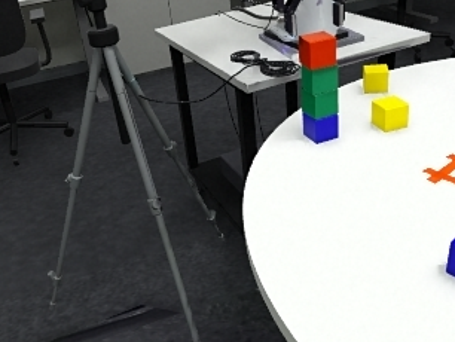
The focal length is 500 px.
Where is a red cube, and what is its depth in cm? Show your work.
Position in the image: (310, 49)
Opposite edges: (298, 50), (336, 50)
Size in pixels = 336 - 298 = 38 px
Real size: about 6.3 cm
Distance from the camera = focal length * real size / size in pixels = 500 * 6.3 / 38 = 82.9 cm
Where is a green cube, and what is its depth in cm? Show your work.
Position in the image: (327, 81)
Opposite edges: (301, 79), (337, 79)
Size in pixels = 337 - 301 = 36 px
Real size: about 6.2 cm
Distance from the camera = focal length * real size / size in pixels = 500 * 6.2 / 36 = 86.1 cm
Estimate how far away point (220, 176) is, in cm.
209.2
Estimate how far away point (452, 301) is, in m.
0.583
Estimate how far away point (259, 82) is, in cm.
131.0
